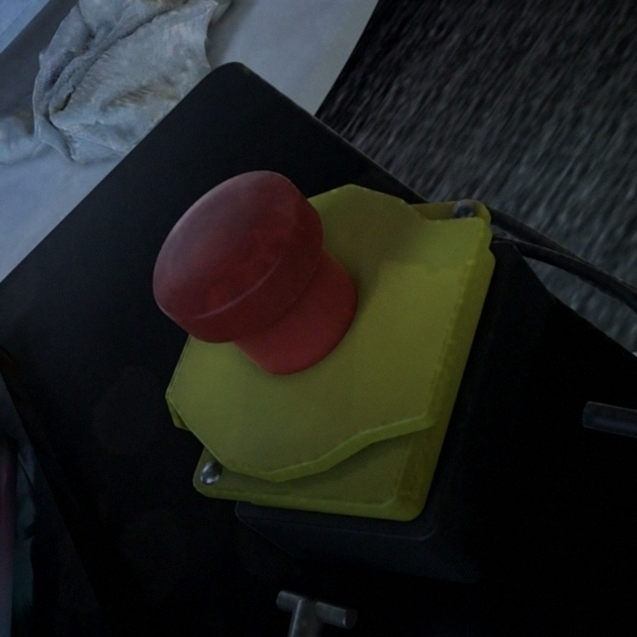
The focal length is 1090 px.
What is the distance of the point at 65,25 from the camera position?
0.771 metres

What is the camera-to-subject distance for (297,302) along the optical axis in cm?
23.2

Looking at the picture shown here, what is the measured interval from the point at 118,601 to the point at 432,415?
0.141m

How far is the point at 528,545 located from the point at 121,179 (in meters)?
0.266

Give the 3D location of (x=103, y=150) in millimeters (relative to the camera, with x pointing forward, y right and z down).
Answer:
(758, -149, -117)

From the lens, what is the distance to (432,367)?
22.3 cm

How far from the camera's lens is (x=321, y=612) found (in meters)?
0.254

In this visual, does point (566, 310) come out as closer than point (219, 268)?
No

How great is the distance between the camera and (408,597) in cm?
26.3

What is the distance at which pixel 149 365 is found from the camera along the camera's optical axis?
14.73 inches

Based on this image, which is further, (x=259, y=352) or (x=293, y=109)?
(x=293, y=109)

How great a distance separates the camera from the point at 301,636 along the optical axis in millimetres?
252

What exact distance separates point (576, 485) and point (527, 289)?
51mm

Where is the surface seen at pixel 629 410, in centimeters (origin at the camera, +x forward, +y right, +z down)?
(24.5, 7.0, 2.1)

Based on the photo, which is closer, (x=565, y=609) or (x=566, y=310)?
(x=565, y=609)

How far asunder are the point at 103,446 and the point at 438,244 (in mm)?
167

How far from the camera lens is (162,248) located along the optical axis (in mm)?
244

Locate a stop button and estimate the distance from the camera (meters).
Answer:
(416, 417), 0.218 meters
